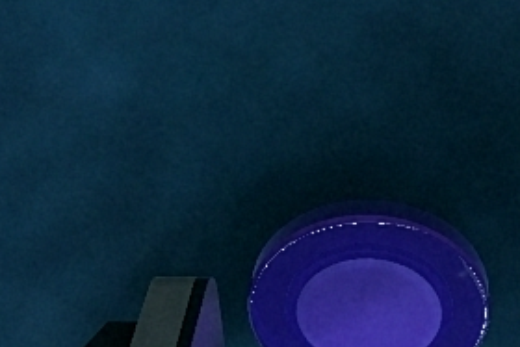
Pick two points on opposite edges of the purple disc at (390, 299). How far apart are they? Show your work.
Real size ≈ 3.0 cm
Endpoints: (249, 299), (490, 299)
Size in the image = 490 − 249 = 241 px
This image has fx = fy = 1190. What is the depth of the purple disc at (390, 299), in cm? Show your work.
Distance = focal length × real size / size in the image = 1190 × 3.0 / 241 = 14.8 cm
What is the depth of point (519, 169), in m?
0.142
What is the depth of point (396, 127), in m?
0.139
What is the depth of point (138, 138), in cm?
13.9
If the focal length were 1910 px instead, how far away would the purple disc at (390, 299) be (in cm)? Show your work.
Distance = focal length × real size / size in the image = 1910 × 3.0 / 241 = 23.8 cm
